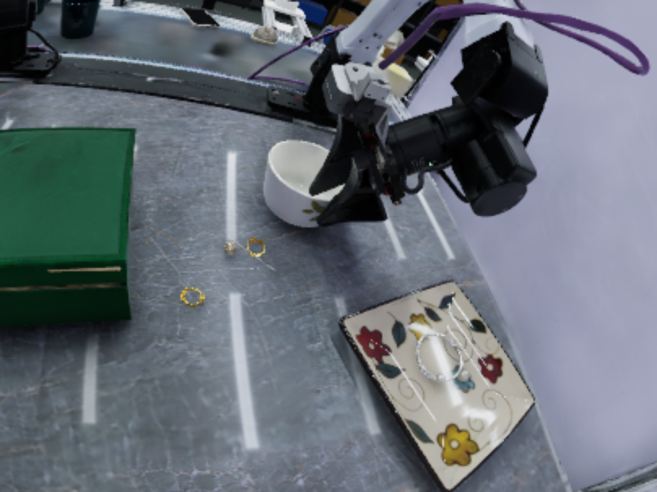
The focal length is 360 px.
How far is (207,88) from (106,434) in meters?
0.574

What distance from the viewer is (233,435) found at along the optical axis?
26.1 centimetres

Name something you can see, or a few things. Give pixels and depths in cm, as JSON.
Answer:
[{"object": "floral tray", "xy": [443, 440], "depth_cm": 31.9}, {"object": "silver bracelet", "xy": [459, 375], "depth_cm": 37.4}]

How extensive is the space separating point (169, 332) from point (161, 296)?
38 mm

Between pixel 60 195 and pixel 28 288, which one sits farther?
pixel 60 195

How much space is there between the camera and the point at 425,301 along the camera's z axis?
0.434m

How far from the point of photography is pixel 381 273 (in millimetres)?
460

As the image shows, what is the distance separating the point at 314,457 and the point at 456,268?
37.0cm

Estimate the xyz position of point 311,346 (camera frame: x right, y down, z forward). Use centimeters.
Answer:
(-1.8, 10.0, 34.9)

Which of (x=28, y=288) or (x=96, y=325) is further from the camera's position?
(x=96, y=325)

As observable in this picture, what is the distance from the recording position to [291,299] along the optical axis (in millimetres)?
378

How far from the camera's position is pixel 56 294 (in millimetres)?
226

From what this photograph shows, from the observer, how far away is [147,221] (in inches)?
14.39

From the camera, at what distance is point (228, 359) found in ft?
1.002

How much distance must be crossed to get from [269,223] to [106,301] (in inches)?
8.84

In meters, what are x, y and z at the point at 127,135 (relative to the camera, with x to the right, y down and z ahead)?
(-0.203, -0.113, 0.315)

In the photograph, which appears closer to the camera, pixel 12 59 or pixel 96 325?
pixel 96 325

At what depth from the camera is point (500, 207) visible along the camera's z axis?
1.025ft
